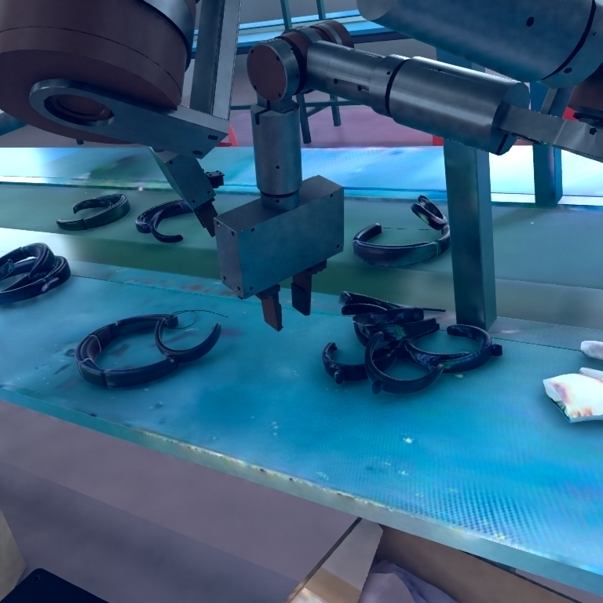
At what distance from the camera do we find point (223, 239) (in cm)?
71.5

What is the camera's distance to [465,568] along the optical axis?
0.744m

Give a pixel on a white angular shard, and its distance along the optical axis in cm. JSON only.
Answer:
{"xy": [573, 400], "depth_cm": 67.3}

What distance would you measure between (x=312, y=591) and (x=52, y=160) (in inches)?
70.29

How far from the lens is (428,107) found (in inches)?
22.04

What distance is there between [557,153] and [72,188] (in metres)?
1.243

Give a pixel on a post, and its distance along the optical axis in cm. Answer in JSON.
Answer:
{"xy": [464, 215], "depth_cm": 79.6}

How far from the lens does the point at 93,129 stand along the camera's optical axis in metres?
0.314

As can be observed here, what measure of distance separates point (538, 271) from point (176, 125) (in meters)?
0.786

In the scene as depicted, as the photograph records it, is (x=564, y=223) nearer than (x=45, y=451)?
Yes

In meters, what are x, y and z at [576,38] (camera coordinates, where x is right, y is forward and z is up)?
(0.166, 0.417, 0.159)

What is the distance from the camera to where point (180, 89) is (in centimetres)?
30.0

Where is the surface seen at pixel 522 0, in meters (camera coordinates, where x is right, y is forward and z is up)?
(0.126, 0.393, 0.172)

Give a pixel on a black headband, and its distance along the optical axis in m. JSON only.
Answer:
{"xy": [86, 371], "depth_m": 0.889}

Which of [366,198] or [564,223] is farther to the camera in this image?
[366,198]

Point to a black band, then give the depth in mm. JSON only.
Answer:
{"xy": [121, 206], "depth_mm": 1522}

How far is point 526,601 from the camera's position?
706 mm

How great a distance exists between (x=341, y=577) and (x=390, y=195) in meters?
0.795

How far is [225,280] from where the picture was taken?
2.465 feet

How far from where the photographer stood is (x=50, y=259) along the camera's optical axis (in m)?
1.234

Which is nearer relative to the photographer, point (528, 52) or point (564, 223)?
point (528, 52)
